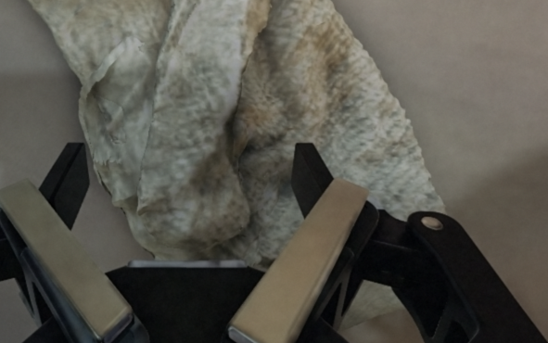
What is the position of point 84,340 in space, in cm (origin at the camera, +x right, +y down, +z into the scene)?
(-3.7, 3.1, 7.1)

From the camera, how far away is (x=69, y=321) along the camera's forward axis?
0.073 meters

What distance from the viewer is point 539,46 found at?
0.210 meters

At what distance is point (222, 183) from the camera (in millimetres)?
168

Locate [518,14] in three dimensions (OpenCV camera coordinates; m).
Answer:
(0.111, -0.078, 0.198)

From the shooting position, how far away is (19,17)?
0.144 m

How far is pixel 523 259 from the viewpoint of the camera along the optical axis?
0.297m

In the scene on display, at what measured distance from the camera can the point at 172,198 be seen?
0.154 m

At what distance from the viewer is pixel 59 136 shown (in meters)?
0.182

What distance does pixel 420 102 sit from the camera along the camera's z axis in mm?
215

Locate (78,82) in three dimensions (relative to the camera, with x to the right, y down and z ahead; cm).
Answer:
(-10.1, -4.5, 16.8)

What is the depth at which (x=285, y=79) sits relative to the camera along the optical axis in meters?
0.166
